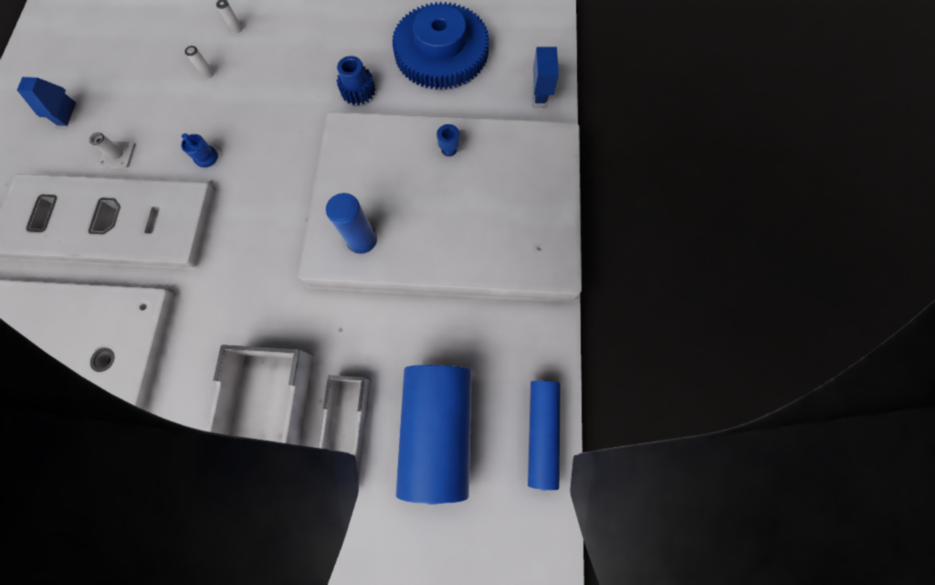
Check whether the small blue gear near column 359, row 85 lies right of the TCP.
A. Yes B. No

B. No

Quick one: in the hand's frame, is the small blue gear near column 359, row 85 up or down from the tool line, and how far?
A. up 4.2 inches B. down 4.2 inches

A. up 4.2 inches

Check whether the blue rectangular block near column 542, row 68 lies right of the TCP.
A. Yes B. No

A. Yes

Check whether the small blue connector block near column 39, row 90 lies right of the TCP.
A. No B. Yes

A. No

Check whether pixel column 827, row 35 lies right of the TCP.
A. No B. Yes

B. Yes

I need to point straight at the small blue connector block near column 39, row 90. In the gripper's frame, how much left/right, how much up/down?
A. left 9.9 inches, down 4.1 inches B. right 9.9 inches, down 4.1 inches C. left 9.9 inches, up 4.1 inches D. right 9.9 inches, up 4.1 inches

C. left 9.9 inches, up 4.1 inches

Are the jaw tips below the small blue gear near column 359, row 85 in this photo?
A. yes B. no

A. yes

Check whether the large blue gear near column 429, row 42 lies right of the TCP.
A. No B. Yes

A. No

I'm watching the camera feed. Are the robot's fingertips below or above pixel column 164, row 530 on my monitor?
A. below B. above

B. above

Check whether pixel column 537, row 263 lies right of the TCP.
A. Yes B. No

A. Yes

